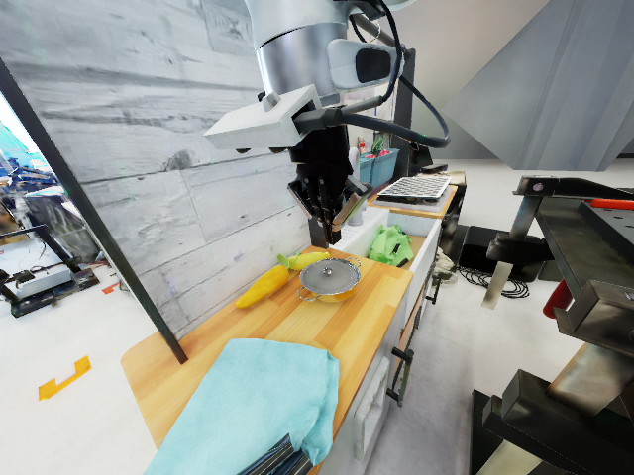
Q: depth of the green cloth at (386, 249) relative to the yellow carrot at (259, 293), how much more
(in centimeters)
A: 23.9
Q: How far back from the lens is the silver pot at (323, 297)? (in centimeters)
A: 32.7
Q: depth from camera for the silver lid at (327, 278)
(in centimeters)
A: 34.3
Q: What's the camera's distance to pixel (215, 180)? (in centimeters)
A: 30.1
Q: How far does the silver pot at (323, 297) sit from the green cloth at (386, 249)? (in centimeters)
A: 32.7
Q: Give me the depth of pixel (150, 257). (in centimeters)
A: 25.3
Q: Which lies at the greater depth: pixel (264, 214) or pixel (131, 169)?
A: pixel (264, 214)
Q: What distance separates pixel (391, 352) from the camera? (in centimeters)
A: 42.0
